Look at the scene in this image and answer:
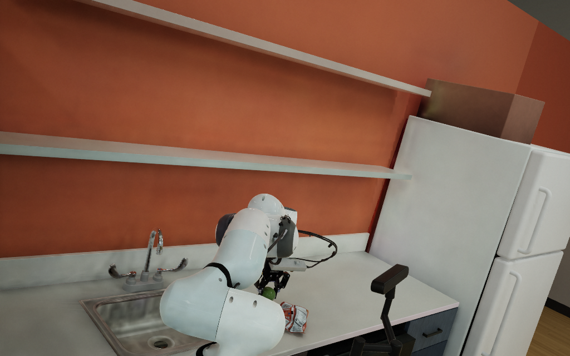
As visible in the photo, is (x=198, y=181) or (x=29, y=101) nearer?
(x=29, y=101)

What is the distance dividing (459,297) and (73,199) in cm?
177.0

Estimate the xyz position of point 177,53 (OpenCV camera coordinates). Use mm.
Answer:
(-372, -429, 1680)

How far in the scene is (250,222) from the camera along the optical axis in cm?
113.1

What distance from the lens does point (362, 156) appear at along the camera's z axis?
2.506 meters

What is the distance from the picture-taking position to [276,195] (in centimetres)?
219.3

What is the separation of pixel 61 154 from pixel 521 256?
197.9 cm

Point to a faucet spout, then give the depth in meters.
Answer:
(147, 264), 1.728 meters

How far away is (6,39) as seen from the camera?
134.3 cm

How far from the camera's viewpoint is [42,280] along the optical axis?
1.598 m

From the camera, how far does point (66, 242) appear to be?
5.345 feet

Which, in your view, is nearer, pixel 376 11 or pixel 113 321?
pixel 113 321

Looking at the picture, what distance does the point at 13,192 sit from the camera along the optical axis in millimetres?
1474

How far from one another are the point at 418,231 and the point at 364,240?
32.7cm

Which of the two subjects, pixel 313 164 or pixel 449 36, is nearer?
pixel 313 164

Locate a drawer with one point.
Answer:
[432,327]

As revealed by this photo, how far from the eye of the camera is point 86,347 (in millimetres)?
1345

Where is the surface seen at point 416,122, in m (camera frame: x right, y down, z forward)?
(0.686, -0.289, 2.536)

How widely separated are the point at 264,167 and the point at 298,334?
0.609 m
